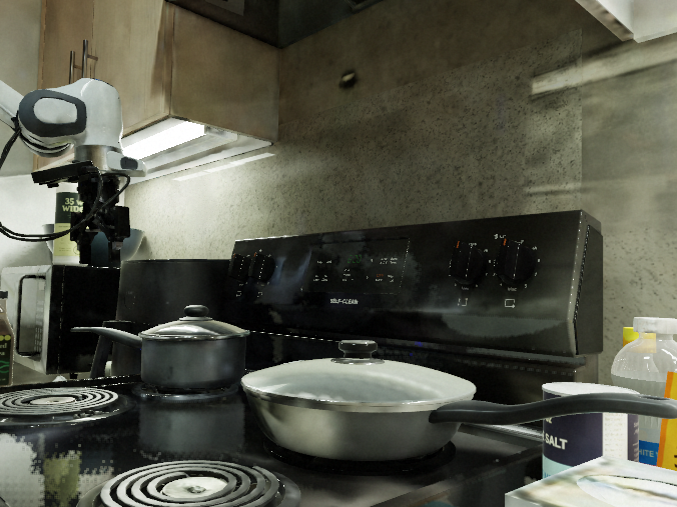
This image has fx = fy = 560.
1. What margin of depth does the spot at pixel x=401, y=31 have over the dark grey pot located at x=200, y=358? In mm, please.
The depth of the spot at pixel x=401, y=31 minus the depth of the dark grey pot located at x=200, y=358 comes out to 170 mm.
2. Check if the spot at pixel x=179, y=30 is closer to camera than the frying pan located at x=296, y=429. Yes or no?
no
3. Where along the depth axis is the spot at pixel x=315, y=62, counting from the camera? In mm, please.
The scene depth at the spot at pixel x=315, y=62 is 1260 mm.
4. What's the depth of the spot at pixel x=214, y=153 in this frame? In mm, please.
The distance from the camera to the spot at pixel x=214, y=153 comes out to 1529 mm.
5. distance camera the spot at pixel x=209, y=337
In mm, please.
The estimated depth of the spot at pixel x=209, y=337 from the camera is 917 mm.
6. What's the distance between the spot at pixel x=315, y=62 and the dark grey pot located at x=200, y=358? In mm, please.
The spot at pixel x=315, y=62 and the dark grey pot located at x=200, y=358 sit about 711 mm from each other.
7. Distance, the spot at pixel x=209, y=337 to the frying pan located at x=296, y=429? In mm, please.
The estimated distance from the frying pan located at x=296, y=429 to the spot at pixel x=209, y=337 is 411 mm.
